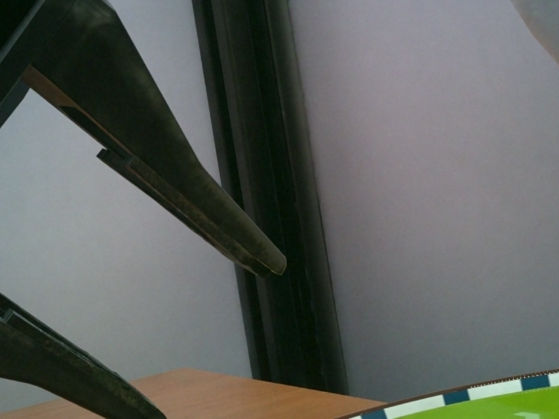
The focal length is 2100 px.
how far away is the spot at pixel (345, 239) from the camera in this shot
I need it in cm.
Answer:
84.6 cm
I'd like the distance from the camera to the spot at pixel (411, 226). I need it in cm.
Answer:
79.9 cm
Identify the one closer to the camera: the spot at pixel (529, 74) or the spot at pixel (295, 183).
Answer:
the spot at pixel (529, 74)
